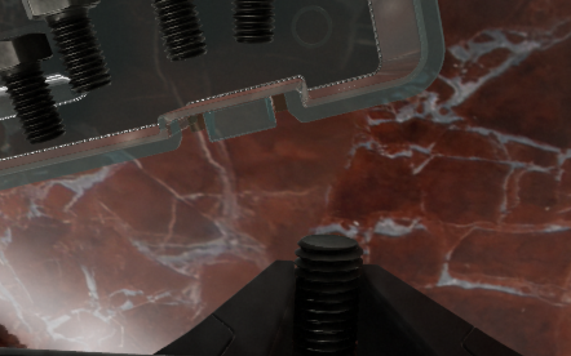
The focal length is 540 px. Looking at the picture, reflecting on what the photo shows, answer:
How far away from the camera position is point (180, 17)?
6.53 inches

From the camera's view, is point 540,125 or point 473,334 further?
point 540,125

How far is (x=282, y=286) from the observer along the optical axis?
0.303 feet

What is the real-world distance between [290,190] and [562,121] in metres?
0.10

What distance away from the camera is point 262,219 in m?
0.19

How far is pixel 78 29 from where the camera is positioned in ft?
0.55

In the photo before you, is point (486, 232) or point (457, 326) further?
point (486, 232)

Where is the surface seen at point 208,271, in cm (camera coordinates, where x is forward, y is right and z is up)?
(19.7, -2.9, -3.5)

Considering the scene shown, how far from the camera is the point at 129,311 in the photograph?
0.657 ft

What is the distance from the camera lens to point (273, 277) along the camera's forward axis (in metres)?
0.10

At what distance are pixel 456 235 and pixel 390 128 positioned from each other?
0.151 feet

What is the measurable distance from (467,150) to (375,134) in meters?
0.03

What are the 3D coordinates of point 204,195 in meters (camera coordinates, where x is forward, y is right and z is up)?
(0.193, -0.029, -0.006)

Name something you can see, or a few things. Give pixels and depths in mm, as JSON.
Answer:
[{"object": "black bolt", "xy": [76, 49], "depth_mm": 169}]

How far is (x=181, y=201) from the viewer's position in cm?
19.3

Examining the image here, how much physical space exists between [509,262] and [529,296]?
1.5 cm

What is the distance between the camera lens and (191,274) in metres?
0.20
